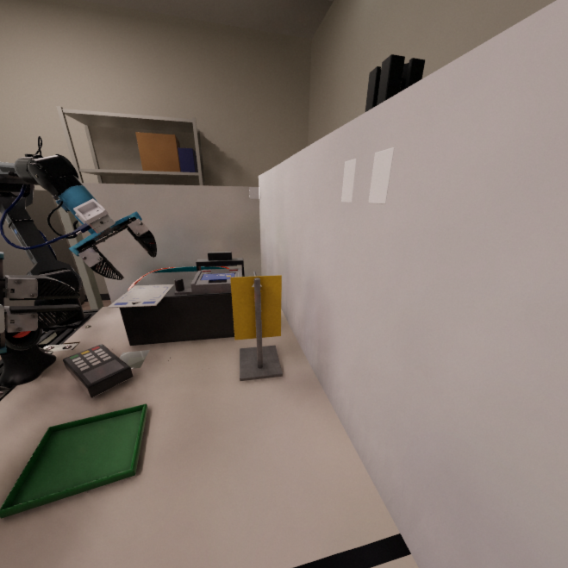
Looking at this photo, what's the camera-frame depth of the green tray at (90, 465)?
32.6 centimeters.
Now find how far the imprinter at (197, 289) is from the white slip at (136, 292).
15.4 centimeters.
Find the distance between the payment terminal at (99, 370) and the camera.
48.3 centimeters.
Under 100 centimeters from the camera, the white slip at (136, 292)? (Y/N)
Y.
